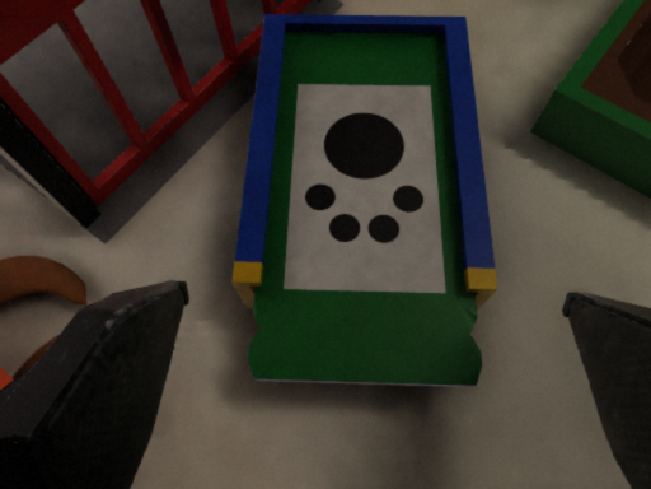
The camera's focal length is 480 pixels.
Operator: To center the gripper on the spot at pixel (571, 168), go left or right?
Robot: right
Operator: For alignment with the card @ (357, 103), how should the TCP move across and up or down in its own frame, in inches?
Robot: The gripper should go 0.1 in left and 1.1 in up.
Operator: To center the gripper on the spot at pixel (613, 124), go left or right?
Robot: right
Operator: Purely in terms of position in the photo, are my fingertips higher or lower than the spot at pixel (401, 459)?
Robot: The fingertips are higher in the photo.
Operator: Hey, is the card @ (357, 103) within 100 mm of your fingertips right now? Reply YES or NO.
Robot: YES
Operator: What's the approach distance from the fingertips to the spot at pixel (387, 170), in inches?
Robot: 2.0 in from the fingertips.
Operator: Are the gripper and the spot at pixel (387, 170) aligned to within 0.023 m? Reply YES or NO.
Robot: YES
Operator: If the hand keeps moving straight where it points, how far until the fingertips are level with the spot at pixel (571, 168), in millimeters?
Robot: 77 mm or so.
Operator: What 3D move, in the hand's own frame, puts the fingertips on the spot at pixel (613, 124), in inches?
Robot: In the end effector's own frame, reaching the spot at pixel (613, 124) takes a move of 3.0 in right, 0.9 in up and 2.6 in forward.
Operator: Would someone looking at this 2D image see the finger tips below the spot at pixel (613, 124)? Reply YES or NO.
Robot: YES.
